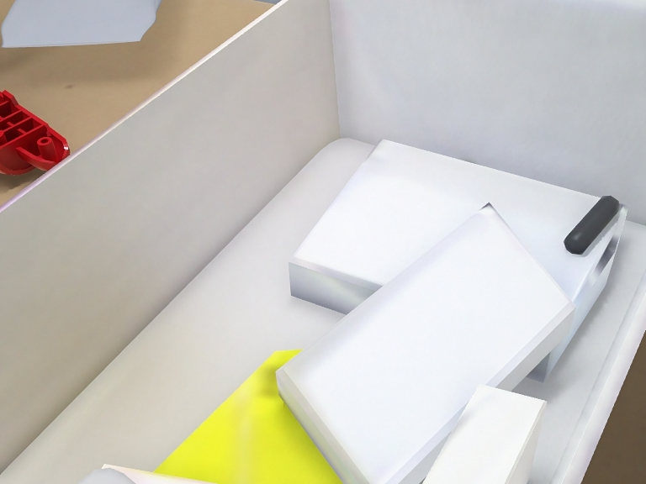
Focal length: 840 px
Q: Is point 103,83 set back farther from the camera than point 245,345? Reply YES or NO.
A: YES
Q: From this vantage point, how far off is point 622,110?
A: ~33.3 centimetres
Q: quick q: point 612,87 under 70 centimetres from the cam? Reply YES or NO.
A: YES
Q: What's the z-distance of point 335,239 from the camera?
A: ~32.2 centimetres
